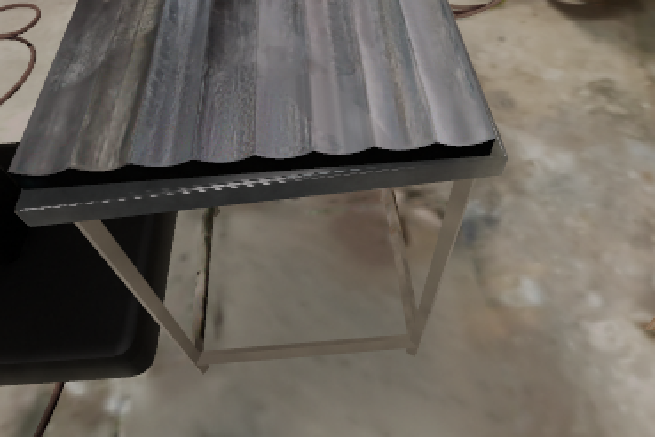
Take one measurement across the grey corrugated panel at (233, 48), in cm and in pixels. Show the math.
Actual span: about 49.2 cm
Endpoints: (51, 62), (457, 32)
Span in the image = sqrt((457 - 51)^2 + (62 - 32)^2) = 407 px
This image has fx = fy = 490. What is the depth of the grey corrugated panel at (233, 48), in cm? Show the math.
Depth = focal length * actual span / span in the image = 490 * 49.2 / 407 = 59.2 cm
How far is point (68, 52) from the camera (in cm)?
60.3
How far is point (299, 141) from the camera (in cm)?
50.5
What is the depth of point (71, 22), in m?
0.635
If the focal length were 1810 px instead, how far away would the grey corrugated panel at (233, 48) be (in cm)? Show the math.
Depth = focal length * actual span / span in the image = 1810 * 49.2 / 407 = 218.8 cm
